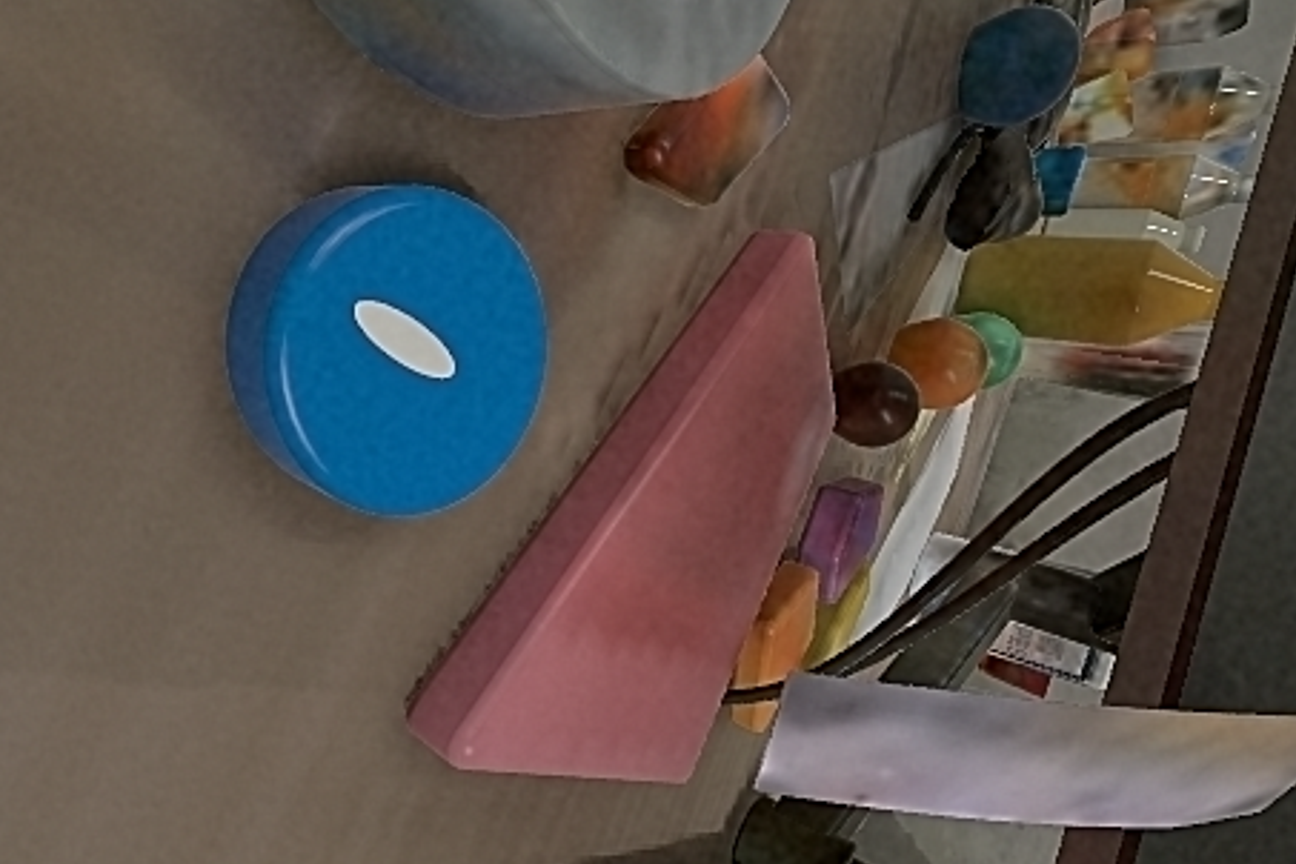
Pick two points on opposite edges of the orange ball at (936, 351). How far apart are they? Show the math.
Actual span ≈ 5.6 cm
Opposite edges: (915, 323), (970, 397)
Span in pixels = √((970 − 915)² + (397 − 323)²) = 92 px
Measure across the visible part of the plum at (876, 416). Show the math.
Actual span ≈ 4.5 cm
Opposite edges: (876, 360), (876, 449)
Span in pixels = 449 − 360 = 89 px
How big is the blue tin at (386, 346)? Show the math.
Actual span ≈ 5.7 cm
Opposite edges: (386, 186), (386, 514)
Span in pixels = 514 − 186 = 328 px
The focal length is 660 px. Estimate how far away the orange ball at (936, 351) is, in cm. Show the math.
Distance = focal length × actual span ÷ span in pixels = 660 × 5.6 ÷ 92 = 40.2 cm
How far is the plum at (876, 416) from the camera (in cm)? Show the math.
Distance = focal length × actual span ÷ span in pixels = 660 × 4.5 ÷ 89 = 33.4 cm
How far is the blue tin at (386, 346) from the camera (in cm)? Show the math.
Distance = focal length × actual span ÷ span in pixels = 660 × 5.7 ÷ 328 = 11.5 cm
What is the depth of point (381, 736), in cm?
16.2
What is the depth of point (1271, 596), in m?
0.108
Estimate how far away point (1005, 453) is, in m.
0.890
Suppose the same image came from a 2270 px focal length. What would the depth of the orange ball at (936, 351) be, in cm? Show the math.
Distance = focal length × actual span ÷ span in pixels = 2270 × 5.6 ÷ 92 = 138.2 cm
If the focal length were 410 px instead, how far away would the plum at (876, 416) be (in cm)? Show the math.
Distance = focal length × actual span ÷ span in pixels = 410 × 4.5 ÷ 89 = 20.7 cm
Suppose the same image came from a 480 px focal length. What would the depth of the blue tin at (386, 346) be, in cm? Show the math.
Distance = focal length × actual span ÷ span in pixels = 480 × 5.7 ÷ 328 = 8.3 cm
